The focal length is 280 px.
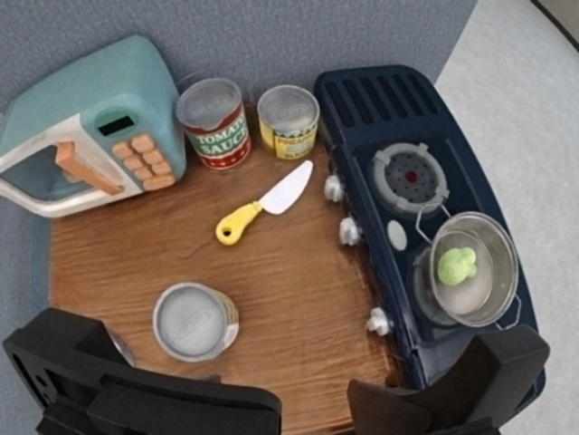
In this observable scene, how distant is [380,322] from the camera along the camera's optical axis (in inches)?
9.22

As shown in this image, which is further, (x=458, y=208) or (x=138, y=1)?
(x=458, y=208)

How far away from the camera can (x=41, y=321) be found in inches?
1.70

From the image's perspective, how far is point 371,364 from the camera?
248 mm

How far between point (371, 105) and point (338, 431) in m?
0.353

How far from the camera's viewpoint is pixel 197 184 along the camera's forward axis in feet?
1.022

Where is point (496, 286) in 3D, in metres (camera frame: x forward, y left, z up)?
(0.214, -0.197, -0.066)

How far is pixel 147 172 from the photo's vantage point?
25.5 centimetres

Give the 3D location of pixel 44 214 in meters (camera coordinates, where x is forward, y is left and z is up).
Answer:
(0.269, 0.314, 0.004)

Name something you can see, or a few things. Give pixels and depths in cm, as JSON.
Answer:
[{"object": "silver pot", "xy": [491, 247], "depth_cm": 22.5}, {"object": "tomato sauce can", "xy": [216, 149], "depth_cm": 27.8}, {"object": "toy knife", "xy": [244, 215], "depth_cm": 28.3}]

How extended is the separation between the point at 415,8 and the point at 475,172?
8.06 inches

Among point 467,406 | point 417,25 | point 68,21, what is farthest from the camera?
point 417,25

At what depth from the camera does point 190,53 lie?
0.847ft

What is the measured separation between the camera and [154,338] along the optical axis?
255 mm

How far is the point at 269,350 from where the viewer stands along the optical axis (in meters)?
0.254

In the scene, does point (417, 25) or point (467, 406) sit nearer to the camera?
point (467, 406)

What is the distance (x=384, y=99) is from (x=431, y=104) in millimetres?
63

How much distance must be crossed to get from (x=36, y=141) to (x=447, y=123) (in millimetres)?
432
